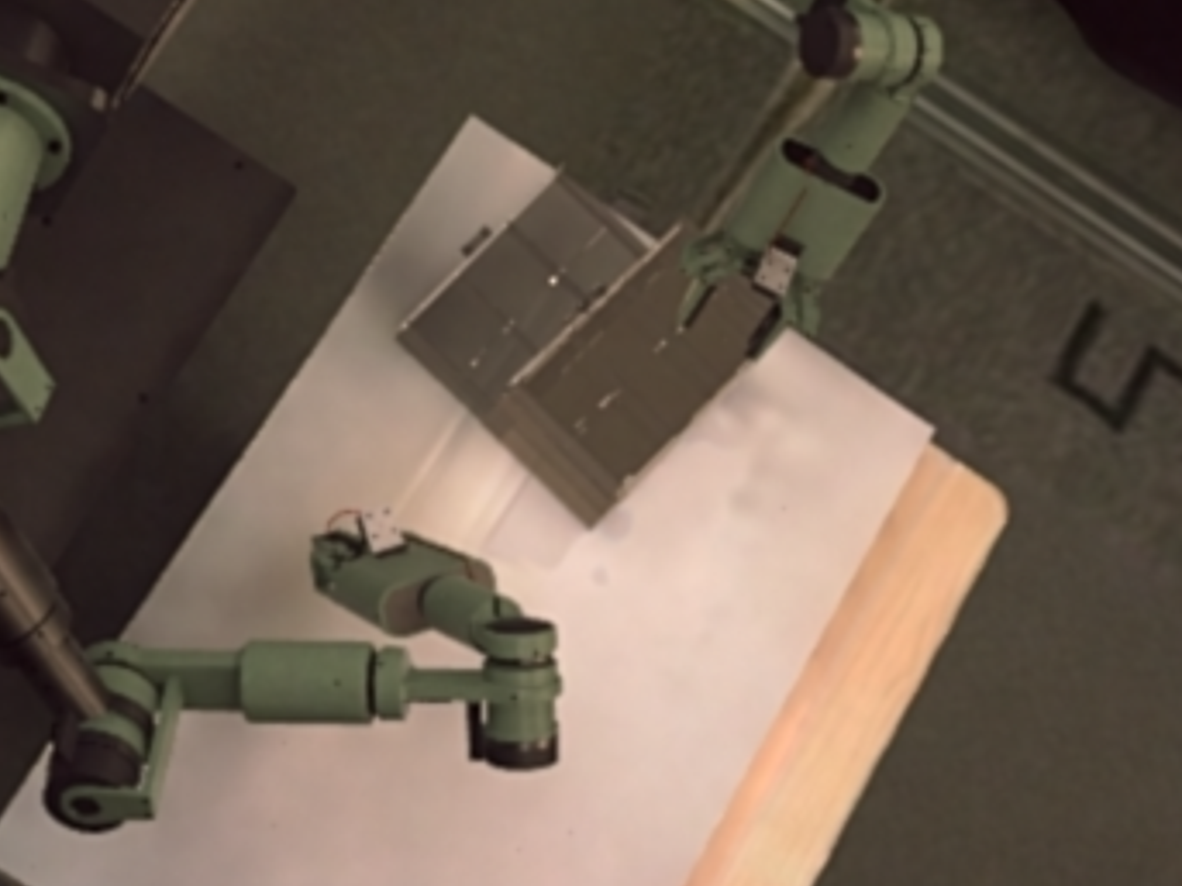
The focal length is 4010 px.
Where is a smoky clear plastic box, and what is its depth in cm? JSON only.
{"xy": [546, 308], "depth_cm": 346.0}
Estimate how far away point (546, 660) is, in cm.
293.8
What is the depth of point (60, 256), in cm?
364.0
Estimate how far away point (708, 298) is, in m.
3.351
